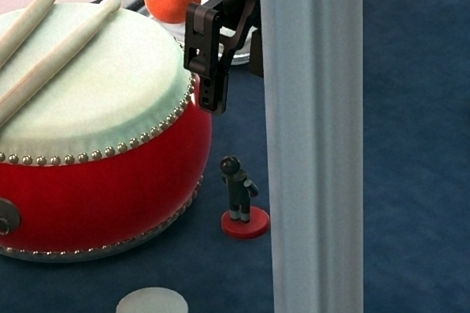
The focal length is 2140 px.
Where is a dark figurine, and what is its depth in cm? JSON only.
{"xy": [247, 227], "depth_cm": 176.2}
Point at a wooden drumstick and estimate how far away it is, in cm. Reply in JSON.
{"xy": [59, 57], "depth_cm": 174.3}
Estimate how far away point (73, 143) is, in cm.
167.8
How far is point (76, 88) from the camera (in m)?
1.731
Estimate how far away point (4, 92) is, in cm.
173.2
